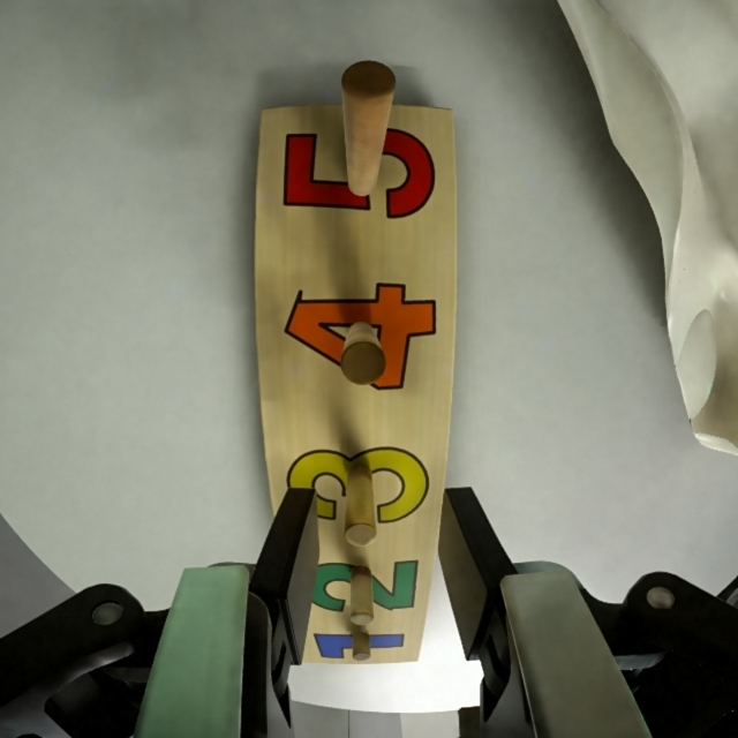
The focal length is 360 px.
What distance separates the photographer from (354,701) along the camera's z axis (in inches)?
6.13

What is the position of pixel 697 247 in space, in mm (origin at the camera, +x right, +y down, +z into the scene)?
(85, -32, 63)

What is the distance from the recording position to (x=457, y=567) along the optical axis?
65 millimetres

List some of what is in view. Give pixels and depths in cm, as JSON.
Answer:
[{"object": "wooden number board", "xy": [366, 271], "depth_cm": 9.2}]

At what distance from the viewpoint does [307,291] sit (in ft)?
0.303

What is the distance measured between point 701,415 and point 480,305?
0.321 feet

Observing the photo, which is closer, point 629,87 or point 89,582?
point 629,87

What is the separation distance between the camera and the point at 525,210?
101 millimetres

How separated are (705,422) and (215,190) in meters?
0.191

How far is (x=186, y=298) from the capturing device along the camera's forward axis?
0.342 feet

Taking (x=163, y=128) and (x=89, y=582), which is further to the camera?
(x=89, y=582)

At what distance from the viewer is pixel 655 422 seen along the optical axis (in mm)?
120

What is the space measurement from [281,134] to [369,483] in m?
0.098

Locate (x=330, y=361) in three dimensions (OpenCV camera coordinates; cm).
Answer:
(-1.0, -0.2, 9.6)

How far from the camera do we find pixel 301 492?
79 mm

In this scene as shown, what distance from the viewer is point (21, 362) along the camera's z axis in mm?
106

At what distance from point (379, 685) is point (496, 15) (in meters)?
0.324

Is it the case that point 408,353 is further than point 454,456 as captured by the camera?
No
